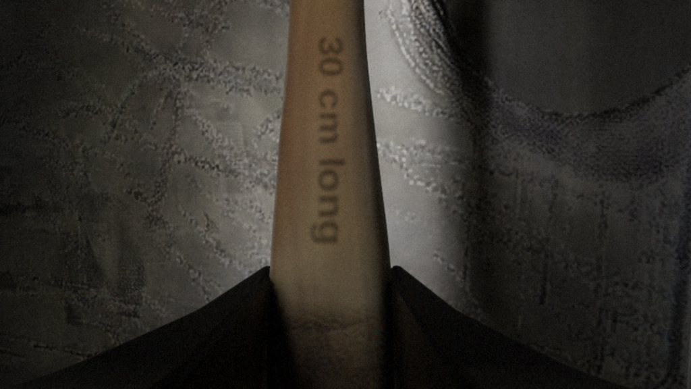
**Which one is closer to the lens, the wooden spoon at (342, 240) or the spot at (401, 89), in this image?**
the wooden spoon at (342, 240)

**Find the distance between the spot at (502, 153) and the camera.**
approx. 177 mm

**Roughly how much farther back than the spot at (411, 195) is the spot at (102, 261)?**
approx. 37 mm

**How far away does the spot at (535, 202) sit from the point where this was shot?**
approx. 173 mm

